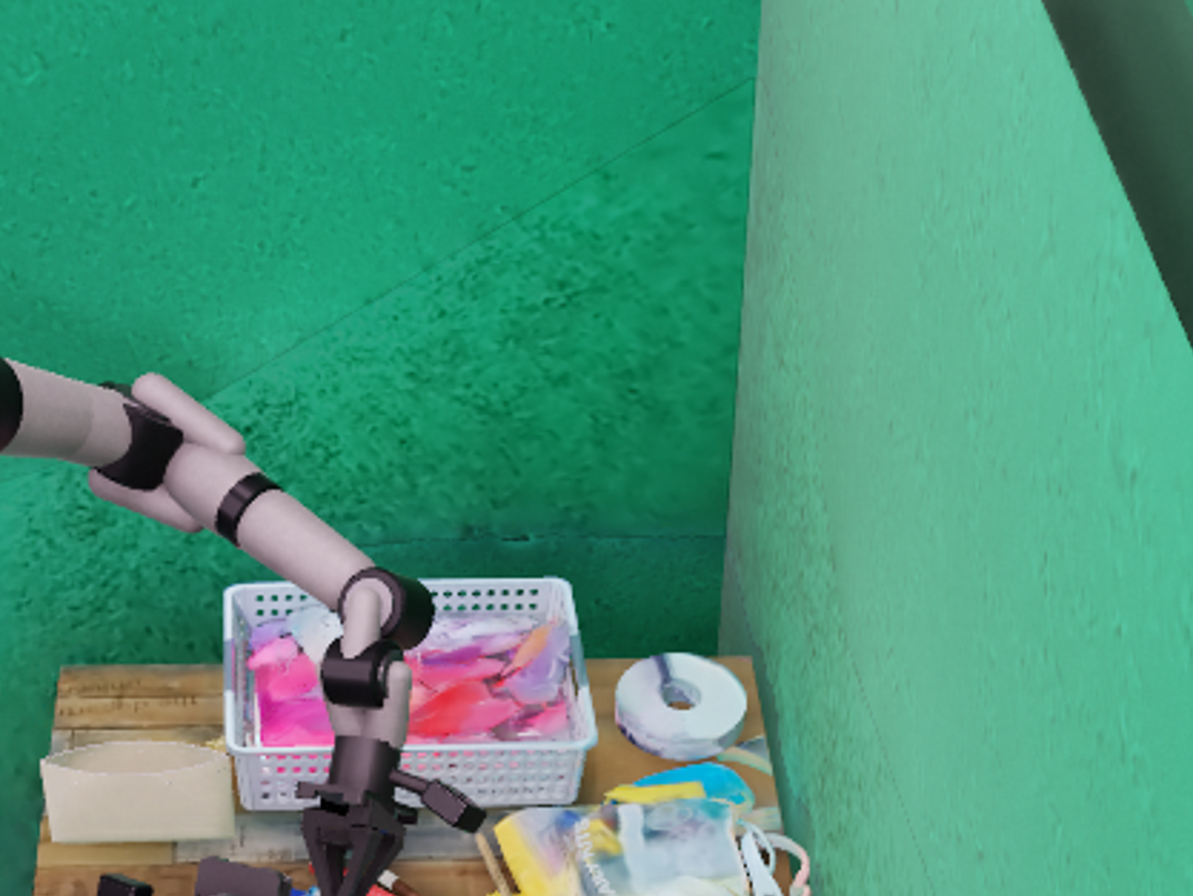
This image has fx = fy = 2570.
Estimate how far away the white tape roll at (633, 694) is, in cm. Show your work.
Real size ≈ 12.5 cm
Opposite edges: (615, 707), (745, 707)
Apparent size = 745 - 615 = 130 px
Distance from the camera = focal length × real size / apparent size = 2570 × 12.5 / 130 = 247.1 cm
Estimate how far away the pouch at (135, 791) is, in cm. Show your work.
Real size ≈ 16.6 cm
Opposite edges: (46, 794), (231, 789)
Apparent size = √((231 - 46)² + (794 - 789)²) = 185 px
Distance from the camera = focal length × real size / apparent size = 2570 × 16.6 / 185 = 230.6 cm
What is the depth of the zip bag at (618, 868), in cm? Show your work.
Real size ≈ 19.5 cm
Opposite edges: (523, 894), (735, 837)
Apparent size = √((735 - 523)² + (894 - 837)²) = 220 px
Distance from the camera = focal length × real size / apparent size = 2570 × 19.5 / 220 = 227.8 cm
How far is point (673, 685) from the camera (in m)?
2.481
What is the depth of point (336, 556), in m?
2.122
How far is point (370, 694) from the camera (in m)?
2.065
